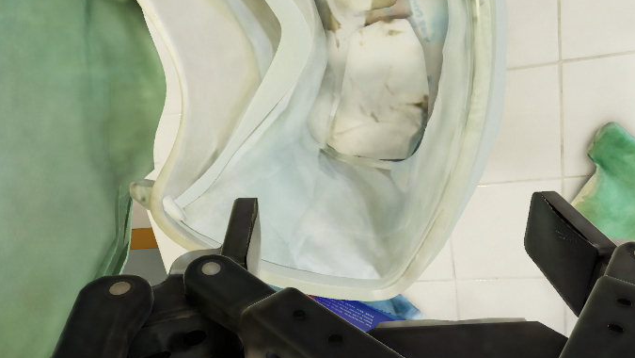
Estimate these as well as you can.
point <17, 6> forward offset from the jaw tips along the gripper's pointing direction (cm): 9.9
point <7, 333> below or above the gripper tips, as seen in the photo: below
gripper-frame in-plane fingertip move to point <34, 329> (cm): 16.3 left, 9.1 down
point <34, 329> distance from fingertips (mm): 195
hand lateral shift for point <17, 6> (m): 0.156 left
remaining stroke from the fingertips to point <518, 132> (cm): 30.2
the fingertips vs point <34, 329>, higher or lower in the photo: higher
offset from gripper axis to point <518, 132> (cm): 18.1 right, 7.6 down
